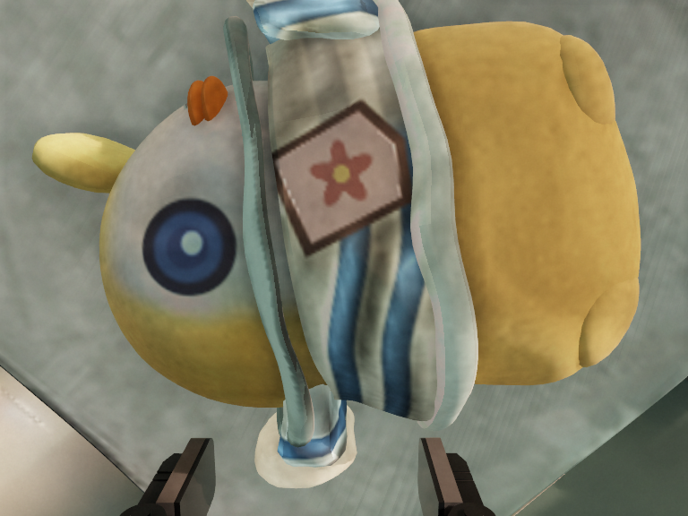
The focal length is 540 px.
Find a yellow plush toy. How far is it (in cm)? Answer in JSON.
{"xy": [348, 244], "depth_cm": 12.0}
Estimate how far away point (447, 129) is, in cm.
12.6
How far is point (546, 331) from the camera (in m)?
0.134
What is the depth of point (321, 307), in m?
0.126
